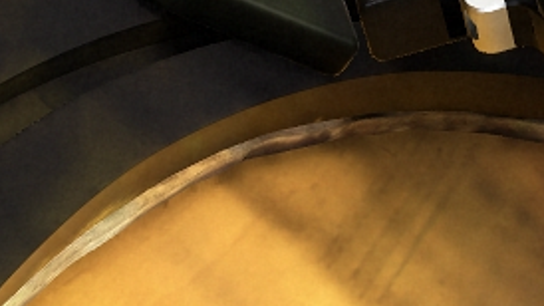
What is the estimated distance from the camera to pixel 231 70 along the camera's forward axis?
43.4 centimetres

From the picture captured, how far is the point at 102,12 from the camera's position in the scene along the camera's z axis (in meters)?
0.418

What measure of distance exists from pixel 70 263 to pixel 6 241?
51 mm

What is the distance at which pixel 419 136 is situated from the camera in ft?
1.750

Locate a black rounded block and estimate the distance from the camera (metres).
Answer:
(318, 16), 0.451 metres

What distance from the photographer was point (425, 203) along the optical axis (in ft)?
1.653

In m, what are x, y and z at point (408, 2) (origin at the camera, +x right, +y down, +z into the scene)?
(0.037, -0.040, 0.400)

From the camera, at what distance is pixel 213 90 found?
0.421 meters

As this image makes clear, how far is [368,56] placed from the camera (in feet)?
1.590

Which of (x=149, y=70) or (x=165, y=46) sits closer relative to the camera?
(x=149, y=70)

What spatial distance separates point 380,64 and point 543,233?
0.099 m

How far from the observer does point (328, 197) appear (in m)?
0.474

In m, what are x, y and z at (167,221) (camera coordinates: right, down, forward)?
(-0.029, 0.019, 0.420)

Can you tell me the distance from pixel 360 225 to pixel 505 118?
10.8cm

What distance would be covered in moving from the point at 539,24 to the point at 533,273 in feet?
0.488

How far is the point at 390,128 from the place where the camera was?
1.686ft
